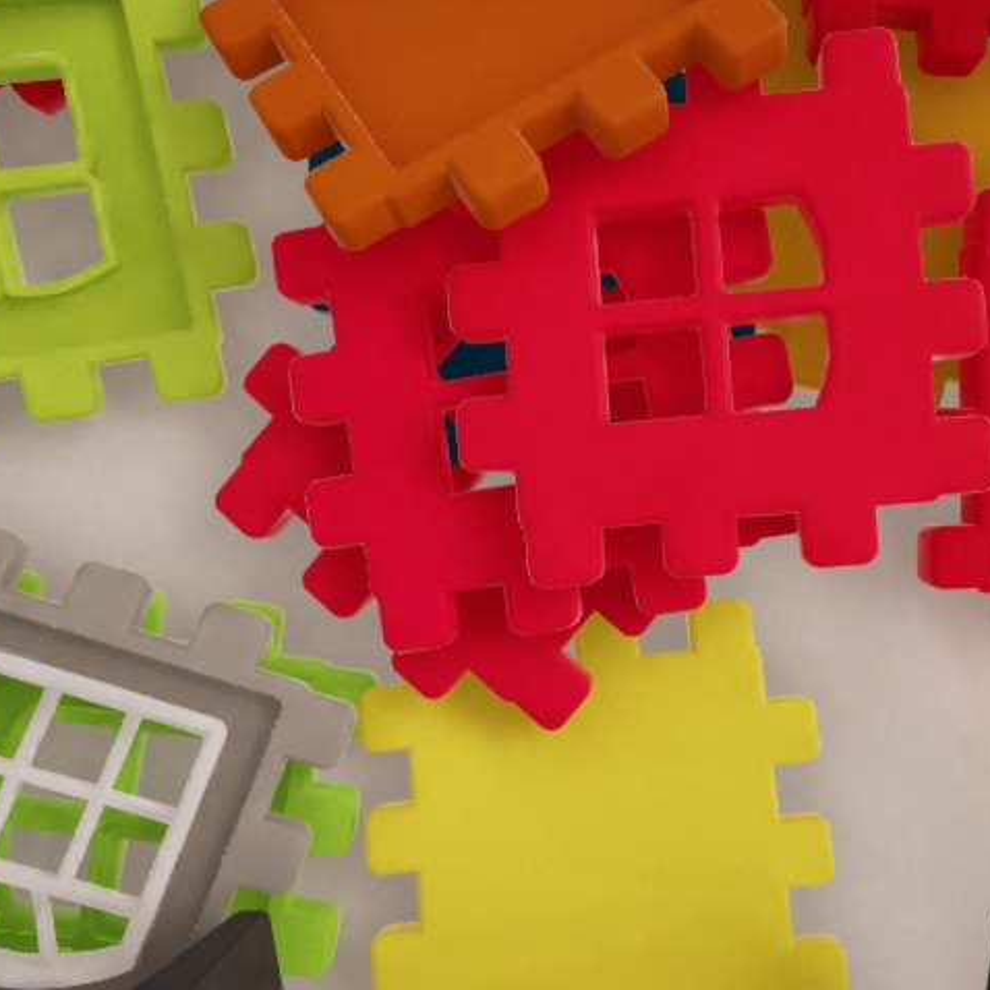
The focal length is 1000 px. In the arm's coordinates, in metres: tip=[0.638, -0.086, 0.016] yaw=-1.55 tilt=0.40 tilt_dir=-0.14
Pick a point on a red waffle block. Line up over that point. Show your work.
Red waffle block: at (889, 444)
Spot straight below the gripper: (626, 906)
Offset right in the picture ≈ 0.026 m
Offset up in the picture ≈ 0.052 m
Picture right, in the arm's axes = (cos(yaw), sin(yaw)) = (cos(-1.55), sin(-1.55)) = (0.021, -1.000)
Picture up, in the arm's axes = (-sin(yaw), cos(yaw)) = (1.000, 0.021)
Move = offset right × picture right + offset up × picture up = 0.026 × (0.021, -1.000) + 0.052 × (1.000, 0.021) = (0.053, -0.025) m
Target = tip + move = (0.638, -0.086) + (0.053, -0.025) = (0.691, -0.111) m
Distance to move = √(0.053² + (-0.025)²) = 0.059 m
Lined up to begin with (within 0.02 m)? 0.059 ≥ 0.02, so no
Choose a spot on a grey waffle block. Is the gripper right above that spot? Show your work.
Grey waffle block: at (104, 609)
Spot straight below the gripper: (626, 906)
Offset right in the picture ≈ -0.058 m
Offset up in the picture ≈ 0.035 m
Picture right, in the arm's axes = (cos(yaw), sin(yaw)) = (cos(-1.55), sin(-1.55)) = (0.021, -1.000)
Picture up, in the arm's axes = (-sin(yaw), cos(yaw)) = (1.000, 0.021)
Move = offset right × picture right + offset up × picture up = -0.058 × (0.021, -1.000) + 0.035 × (1.000, 0.021) = (0.034, 0.059) m
Target = tip + move = (0.638, -0.086) + (0.034, 0.059) = (0.672, -0.027) m
Distance to move = √(0.034² + 0.059²) = 0.068 m
Lined up (within 0.02 m)? 0.068 ≥ 0.02, so no
